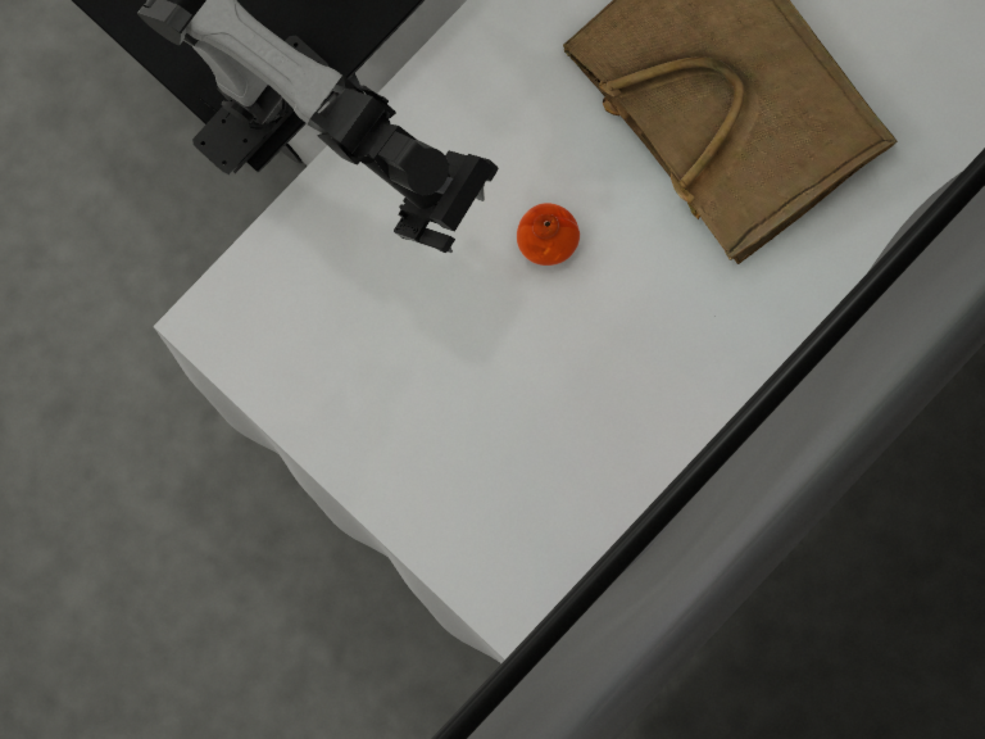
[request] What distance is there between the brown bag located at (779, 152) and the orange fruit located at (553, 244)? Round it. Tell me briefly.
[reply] About 0.3 metres, straight-line.
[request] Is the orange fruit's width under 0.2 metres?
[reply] Yes
